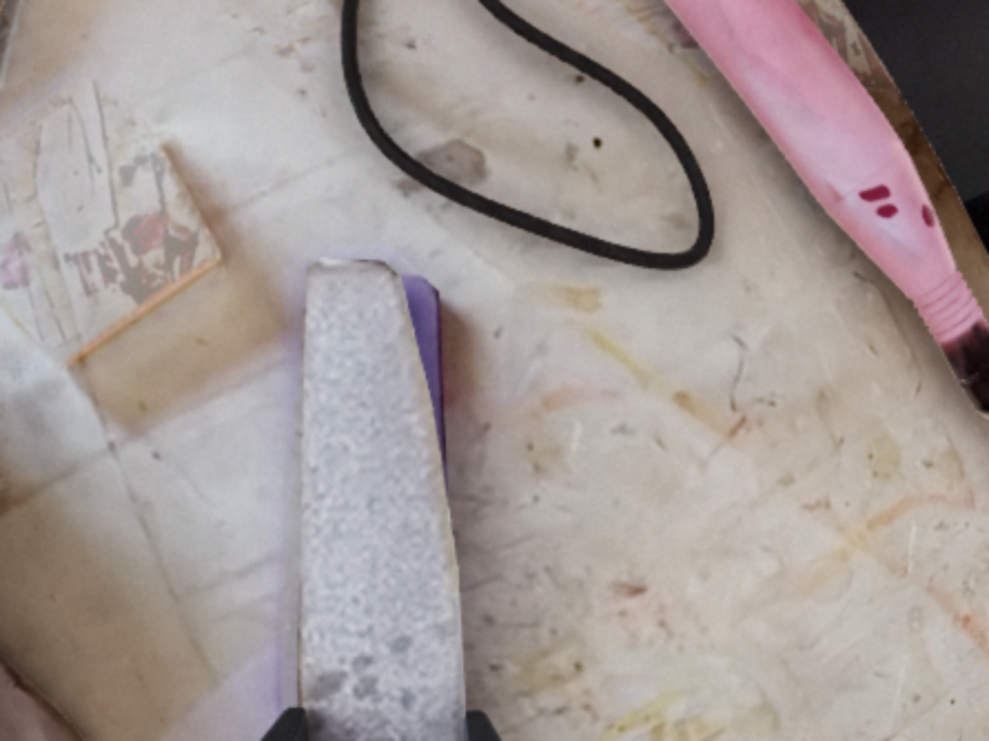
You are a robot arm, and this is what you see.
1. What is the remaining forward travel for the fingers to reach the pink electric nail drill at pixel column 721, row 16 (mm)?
69
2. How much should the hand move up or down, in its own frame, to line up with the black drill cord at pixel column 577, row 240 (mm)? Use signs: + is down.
-70
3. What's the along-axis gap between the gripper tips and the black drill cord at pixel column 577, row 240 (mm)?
60
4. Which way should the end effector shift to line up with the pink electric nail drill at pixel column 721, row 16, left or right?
right
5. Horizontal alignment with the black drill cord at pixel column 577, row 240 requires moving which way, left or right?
right
